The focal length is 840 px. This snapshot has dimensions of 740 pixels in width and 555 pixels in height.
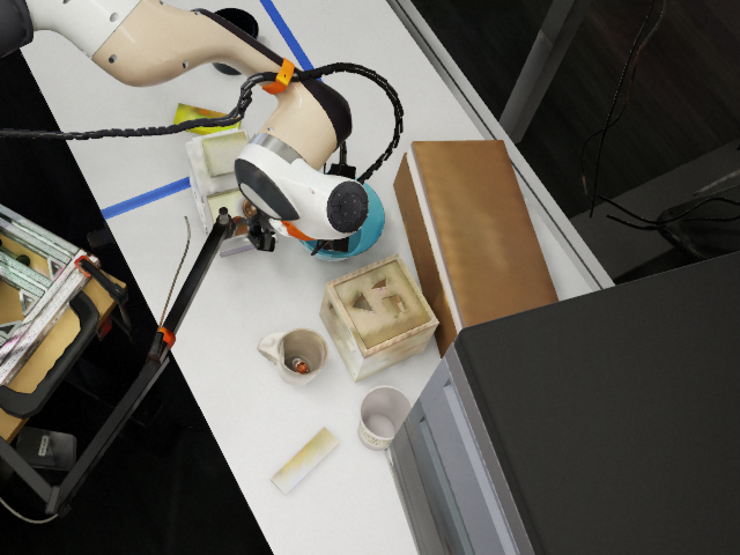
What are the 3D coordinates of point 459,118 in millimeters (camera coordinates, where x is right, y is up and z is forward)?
(188, 333, 1765)

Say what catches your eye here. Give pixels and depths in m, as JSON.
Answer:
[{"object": "white box", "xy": [200, 180], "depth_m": 1.460}, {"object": "wooden shape sorter box", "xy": [330, 311], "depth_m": 1.449}]

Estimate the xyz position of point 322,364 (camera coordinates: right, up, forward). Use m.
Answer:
(-0.080, -0.145, 1.402)

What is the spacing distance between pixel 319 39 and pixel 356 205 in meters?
0.82

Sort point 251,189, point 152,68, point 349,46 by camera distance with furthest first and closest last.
point 349,46 → point 251,189 → point 152,68

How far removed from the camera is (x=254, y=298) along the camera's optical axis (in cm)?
152.8

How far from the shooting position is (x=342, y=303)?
139.8 centimetres

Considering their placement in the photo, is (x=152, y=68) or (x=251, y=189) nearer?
(x=152, y=68)

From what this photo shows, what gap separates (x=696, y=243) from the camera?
6.476ft

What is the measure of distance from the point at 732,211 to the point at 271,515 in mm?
1342

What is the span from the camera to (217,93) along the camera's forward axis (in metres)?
1.71

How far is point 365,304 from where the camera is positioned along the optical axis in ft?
5.08

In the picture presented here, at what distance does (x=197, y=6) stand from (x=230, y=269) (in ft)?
2.07

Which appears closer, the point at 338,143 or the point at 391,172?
the point at 338,143

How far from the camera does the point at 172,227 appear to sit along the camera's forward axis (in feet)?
5.15

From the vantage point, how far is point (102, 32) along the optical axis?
975mm

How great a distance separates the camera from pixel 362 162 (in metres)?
1.69

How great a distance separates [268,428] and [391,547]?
0.28 meters
